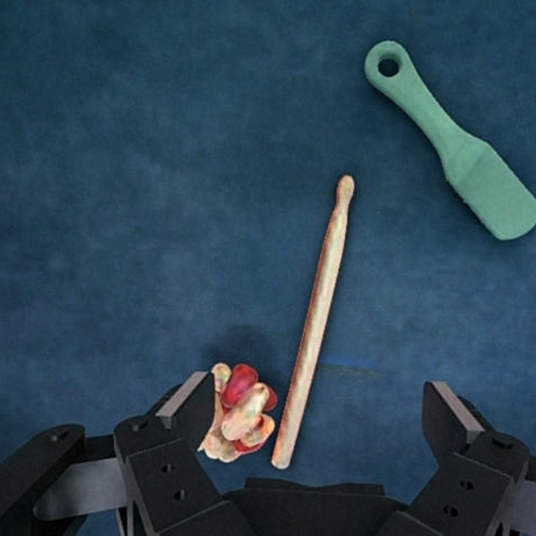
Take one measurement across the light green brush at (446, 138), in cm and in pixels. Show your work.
Actual span ~ 17.0 cm
Endpoints: (371, 49), (525, 232)
Span in pixels = sqrt((525 - 371)**2 + (232 - 49)**2) = 239 px
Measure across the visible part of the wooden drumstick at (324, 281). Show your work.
Actual span ~ 23.7 cm
Endpoints: (280, 468), (350, 176)
Span in pixels = sqrt((350 - 280)**2 + (468 - 176)**2) = 300 px
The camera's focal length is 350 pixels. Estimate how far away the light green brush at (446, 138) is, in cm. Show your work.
Distance from the camera = focal length * actual span / span in pixels = 350 * 17.0 / 239 = 24.9 cm
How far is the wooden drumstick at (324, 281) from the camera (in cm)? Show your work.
Distance from the camera = focal length * actual span / span in pixels = 350 * 23.7 / 300 = 27.6 cm
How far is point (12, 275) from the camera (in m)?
0.298
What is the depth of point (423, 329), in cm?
27.9
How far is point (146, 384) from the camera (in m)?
0.298
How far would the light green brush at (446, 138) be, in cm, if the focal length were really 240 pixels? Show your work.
Distance from the camera = focal length * actual span / span in pixels = 240 * 17.0 / 239 = 17.1 cm
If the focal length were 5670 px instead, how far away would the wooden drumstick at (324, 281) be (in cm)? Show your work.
Distance from the camera = focal length * actual span / span in pixels = 5670 * 23.7 / 300 = 447.9 cm
